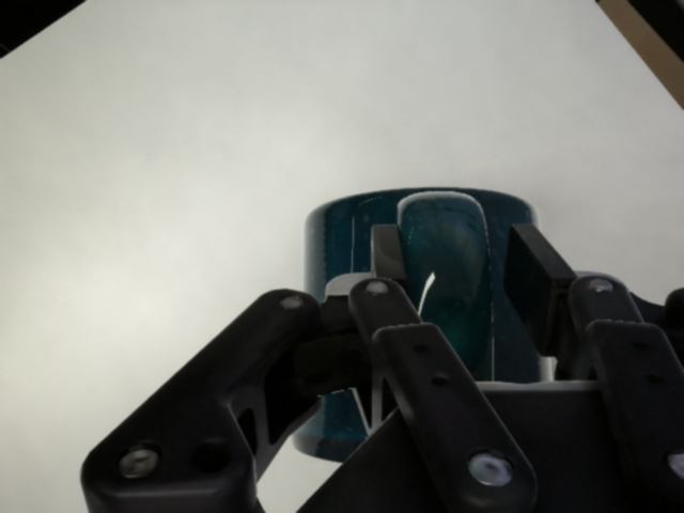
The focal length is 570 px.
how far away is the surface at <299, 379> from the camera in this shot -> 119 mm.
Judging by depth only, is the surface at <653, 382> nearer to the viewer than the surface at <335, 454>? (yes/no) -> Yes.
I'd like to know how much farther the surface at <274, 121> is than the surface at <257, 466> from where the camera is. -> 185 mm.
